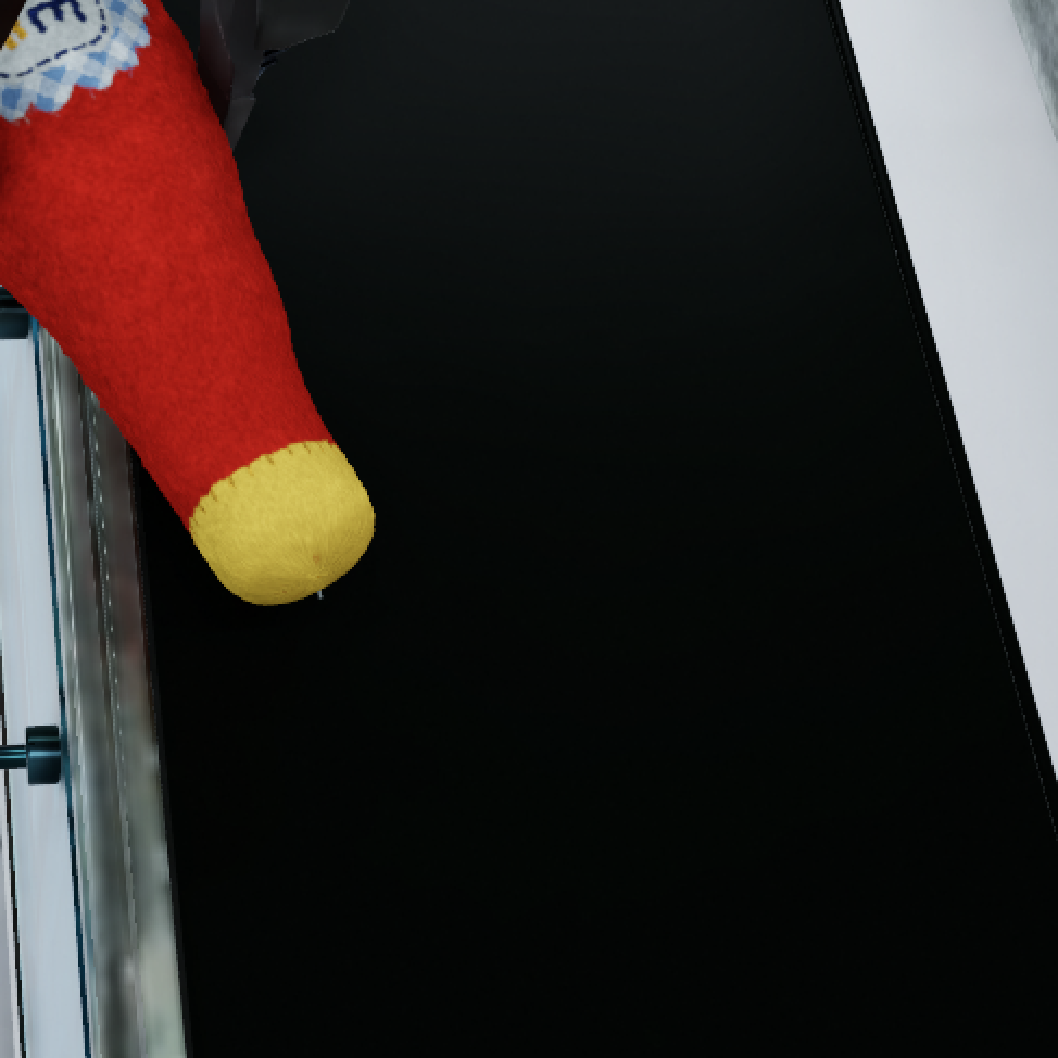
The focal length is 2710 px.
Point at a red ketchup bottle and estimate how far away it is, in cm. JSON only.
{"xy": [209, 385], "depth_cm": 59.1}
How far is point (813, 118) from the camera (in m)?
0.734
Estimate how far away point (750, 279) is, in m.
0.703
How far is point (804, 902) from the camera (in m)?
0.611
